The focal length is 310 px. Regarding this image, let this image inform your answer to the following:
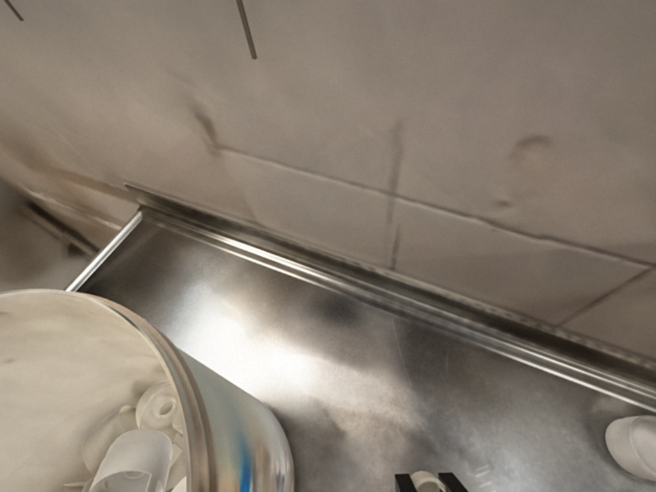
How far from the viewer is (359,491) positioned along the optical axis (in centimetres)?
32.5

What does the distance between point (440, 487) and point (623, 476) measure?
309 mm

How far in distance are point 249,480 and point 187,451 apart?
0.084 m

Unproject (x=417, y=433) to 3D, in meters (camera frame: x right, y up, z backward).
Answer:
(0.099, -0.207, -0.348)

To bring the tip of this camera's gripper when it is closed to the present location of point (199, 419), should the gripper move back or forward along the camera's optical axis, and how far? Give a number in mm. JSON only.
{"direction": "back", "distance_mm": 22}

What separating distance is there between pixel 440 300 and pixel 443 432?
0.475ft

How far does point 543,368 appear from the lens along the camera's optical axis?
0.372 m

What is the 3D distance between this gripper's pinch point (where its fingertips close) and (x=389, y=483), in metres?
0.210

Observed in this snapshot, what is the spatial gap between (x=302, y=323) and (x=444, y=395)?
19.4 centimetres

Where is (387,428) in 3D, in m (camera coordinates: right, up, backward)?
(0.066, -0.204, -0.353)

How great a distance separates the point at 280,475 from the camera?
26.9cm

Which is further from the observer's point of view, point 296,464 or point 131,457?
point 296,464

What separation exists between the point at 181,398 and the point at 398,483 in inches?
4.29

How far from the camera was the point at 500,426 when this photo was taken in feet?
1.132

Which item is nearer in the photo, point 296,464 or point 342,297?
point 296,464

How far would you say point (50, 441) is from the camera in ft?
0.879

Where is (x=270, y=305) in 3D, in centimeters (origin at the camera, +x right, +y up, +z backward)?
(-8.1, -8.3, -44.3)

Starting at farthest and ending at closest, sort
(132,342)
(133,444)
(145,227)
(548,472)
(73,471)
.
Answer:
(145,227), (548,472), (73,471), (133,444), (132,342)

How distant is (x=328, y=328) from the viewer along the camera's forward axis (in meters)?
0.419

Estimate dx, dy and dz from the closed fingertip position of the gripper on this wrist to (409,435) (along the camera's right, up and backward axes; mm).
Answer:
(41, -86, -191)

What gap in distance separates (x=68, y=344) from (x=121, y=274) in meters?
0.301

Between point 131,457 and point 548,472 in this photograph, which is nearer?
point 131,457

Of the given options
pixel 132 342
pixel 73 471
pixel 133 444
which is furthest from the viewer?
pixel 73 471

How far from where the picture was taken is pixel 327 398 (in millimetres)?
374

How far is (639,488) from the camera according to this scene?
309mm

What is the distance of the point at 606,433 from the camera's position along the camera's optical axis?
1.079 ft

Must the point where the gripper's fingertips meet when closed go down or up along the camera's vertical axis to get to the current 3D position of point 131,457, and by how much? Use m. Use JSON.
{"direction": "down", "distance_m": 0.043}
